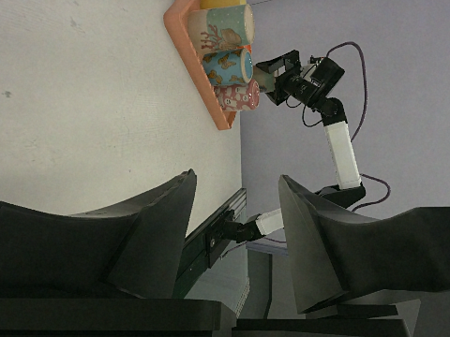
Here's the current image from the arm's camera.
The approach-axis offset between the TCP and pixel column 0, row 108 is 107 mm.
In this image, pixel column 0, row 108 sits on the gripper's left.
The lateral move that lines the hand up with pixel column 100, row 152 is 223 mm left.
